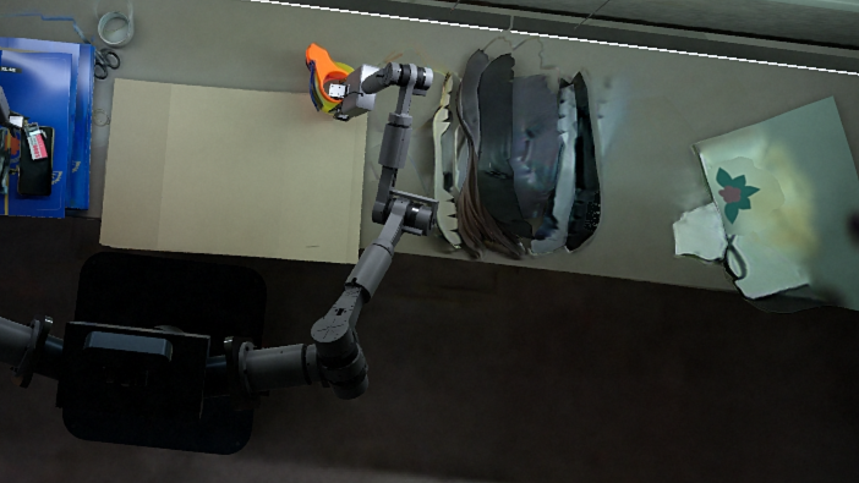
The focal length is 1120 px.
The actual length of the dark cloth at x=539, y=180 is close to 35 cm.
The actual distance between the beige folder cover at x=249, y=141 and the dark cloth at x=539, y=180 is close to 71 cm.
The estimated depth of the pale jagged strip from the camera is 266 cm.
